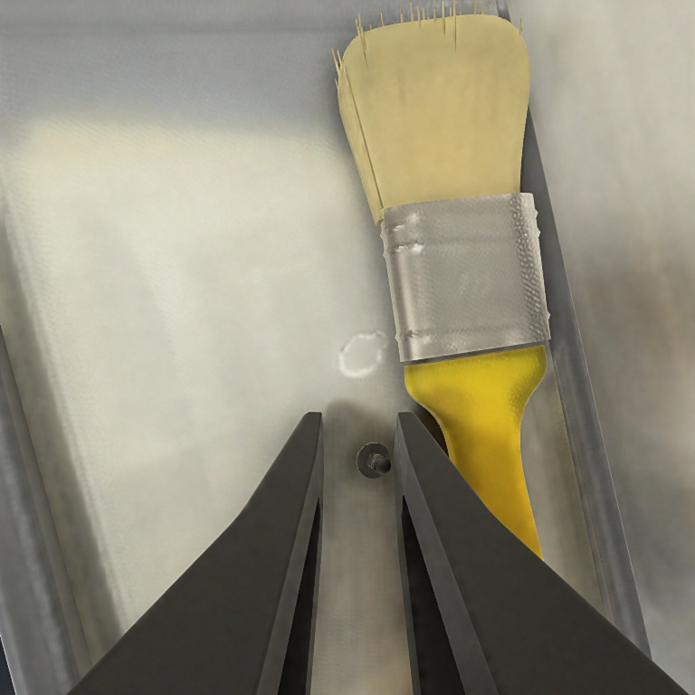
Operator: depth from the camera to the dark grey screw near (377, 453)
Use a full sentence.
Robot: The camera is 100 millimetres from the dark grey screw near (377, 453).
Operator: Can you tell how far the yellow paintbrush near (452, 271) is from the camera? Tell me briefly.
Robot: Looks like 96 millimetres.
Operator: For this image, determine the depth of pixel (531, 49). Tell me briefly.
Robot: Around 130 millimetres.
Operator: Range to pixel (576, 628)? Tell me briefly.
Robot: Maybe 42 millimetres.
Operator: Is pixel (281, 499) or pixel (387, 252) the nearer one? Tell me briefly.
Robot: It's pixel (281, 499).
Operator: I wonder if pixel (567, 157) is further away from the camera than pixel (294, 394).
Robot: yes
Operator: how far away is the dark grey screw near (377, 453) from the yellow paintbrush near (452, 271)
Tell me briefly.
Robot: Roughly 40 millimetres.
